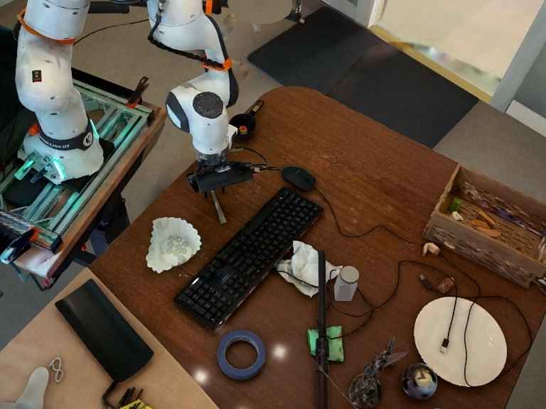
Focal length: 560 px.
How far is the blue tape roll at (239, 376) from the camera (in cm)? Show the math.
Actual span ≈ 11.2 cm
Opposite edges: (241, 330), (241, 379)
Span in the image = 379 − 330 = 49 px
Depth = focal length × actual span ÷ span in the image = 560 × 11.2 ÷ 49 = 128.0 cm
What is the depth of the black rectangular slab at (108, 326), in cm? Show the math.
Actual span ≈ 10.3 cm
Opposite edges: (85, 345), (122, 316)
Span in the image = √((122 − 85)² + (345 − 316)²) = 47 px
Depth = focal length × actual span ÷ span in the image = 560 × 10.3 ÷ 47 = 122.7 cm
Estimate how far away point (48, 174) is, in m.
1.452
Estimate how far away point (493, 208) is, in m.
1.563
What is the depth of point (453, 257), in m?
1.497
